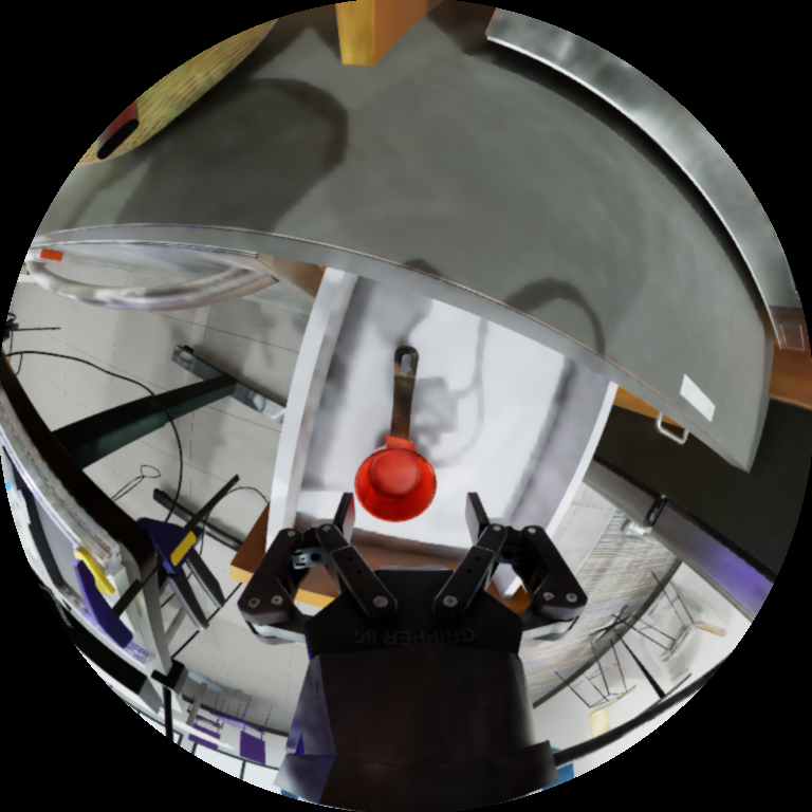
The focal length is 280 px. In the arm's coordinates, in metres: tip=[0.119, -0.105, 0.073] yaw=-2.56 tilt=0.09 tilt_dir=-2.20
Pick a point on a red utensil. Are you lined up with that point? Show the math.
Red utensil: pixel (411, 491)
Spot straight below the gripper: (404, 466)
Gap right in the picture ≈ 0.006 m
Gap up in the picture ≈ -0.023 m
Picture right, in the arm's axes = (cos(yaw), sin(yaw)) = (cos(-2.56), sin(-2.56)) = (-0.836, -0.549)
Picture up, in the arm's axes = (-sin(yaw), cos(yaw)) = (0.549, -0.836)
Move = gap right × picture right + gap up × picture up = 0.006 × (-0.836, -0.549) + (-0.023) × (0.549, -0.836) = (-0.018, 0.016) m
Target = tip + move = (0.119, -0.105) + (-0.018, 0.016) = (0.101, -0.089) m
Length of the move = √((-0.018)² + 0.016²) = 0.024 m
Lined up (within 0.02 m)? 0.024 ≥ 0.02, so no
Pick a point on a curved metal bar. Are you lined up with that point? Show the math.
Curved metal bar: pixel (254, 278)
Spot straight below the gripper: (404, 466)
Gap right in the picture ≈ -0.113 m
Gap up in the picture ≈ 0.157 m
Picture right, in the arm's axes = (cos(yaw), sin(yaw)) = (cos(-2.56), sin(-2.56)) = (-0.836, -0.549)
Picture up, in the arm's axes = (-sin(yaw), cos(yaw)) = (0.549, -0.836)
Move = gap right × picture right + gap up × picture up = -0.113 × (-0.836, -0.549) + 0.157 × (0.549, -0.836) = (0.181, -0.069) m
Target = tip + move = (0.119, -0.105) + (0.181, -0.069) = (0.300, -0.174) m
Length of the move = √(0.181² + (-0.069)²) = 0.194 m
Lined up (within 0.02 m)? 0.194 ≥ 0.02, so no
